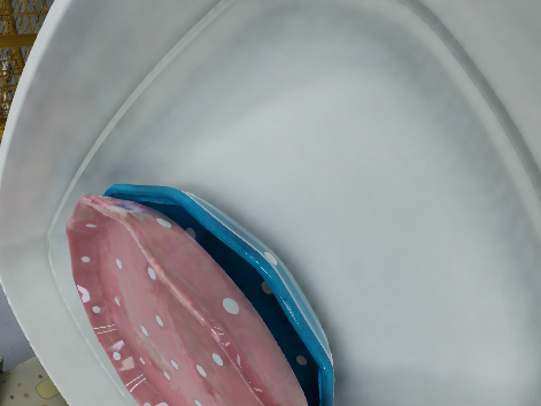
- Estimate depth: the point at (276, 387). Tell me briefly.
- The depth of the point at (276, 387) is 4.3 inches.
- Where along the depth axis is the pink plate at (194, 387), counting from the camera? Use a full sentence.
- Relative to the camera, the pink plate at (194, 387) sits at a depth of 6.9 inches.
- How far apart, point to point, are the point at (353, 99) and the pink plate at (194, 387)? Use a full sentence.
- The pink plate at (194, 387) lies at a distance from the point at (353, 99) of about 6.7 inches.
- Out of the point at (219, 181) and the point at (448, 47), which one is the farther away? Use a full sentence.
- Between the point at (219, 181) and the point at (448, 47), the one lying at greater depth is the point at (219, 181).
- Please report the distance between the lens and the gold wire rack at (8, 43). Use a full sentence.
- The depth at the gold wire rack at (8, 43) is 4.4 inches.
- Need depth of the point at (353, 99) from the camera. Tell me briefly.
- The depth of the point at (353, 99) is 4.7 inches.
